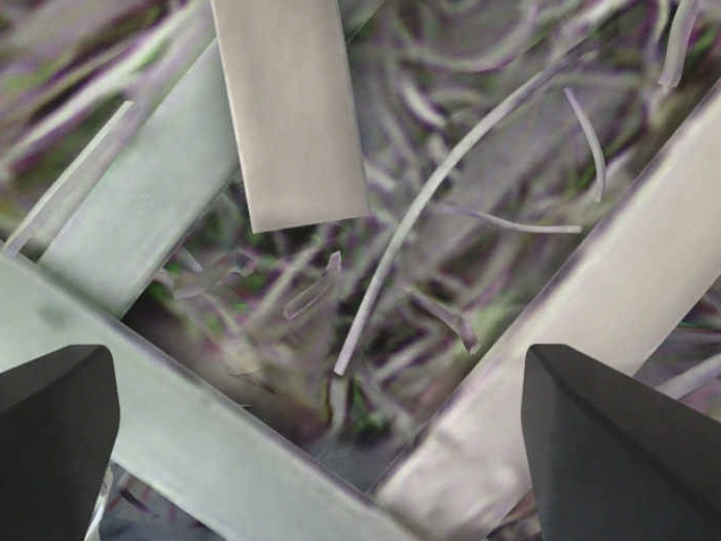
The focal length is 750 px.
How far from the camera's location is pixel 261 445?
15.5 centimetres

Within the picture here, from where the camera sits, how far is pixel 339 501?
6.15 inches

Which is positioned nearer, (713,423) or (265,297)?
(713,423)

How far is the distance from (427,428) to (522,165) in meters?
0.073

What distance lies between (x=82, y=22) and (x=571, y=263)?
11.9 cm

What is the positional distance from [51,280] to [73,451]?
0.092 metres

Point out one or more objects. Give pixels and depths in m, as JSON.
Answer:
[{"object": "flat beige strip", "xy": [271, 36], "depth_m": 0.138}, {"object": "long curved strand", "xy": [411, 217], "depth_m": 0.171}]

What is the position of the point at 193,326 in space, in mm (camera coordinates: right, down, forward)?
(-39, 13, 176)

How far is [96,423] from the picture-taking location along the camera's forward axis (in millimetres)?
78

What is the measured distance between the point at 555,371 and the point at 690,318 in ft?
0.415

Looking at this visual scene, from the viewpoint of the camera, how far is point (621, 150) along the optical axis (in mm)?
176

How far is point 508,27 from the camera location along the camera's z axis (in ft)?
0.551

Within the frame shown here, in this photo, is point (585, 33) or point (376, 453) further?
point (376, 453)

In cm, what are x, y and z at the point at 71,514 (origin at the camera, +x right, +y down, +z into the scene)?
(-2.8, 2.3, 7.2)

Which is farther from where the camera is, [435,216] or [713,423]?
[435,216]

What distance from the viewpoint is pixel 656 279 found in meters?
0.156

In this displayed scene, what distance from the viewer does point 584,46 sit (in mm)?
166

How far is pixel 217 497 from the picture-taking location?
0.155 metres
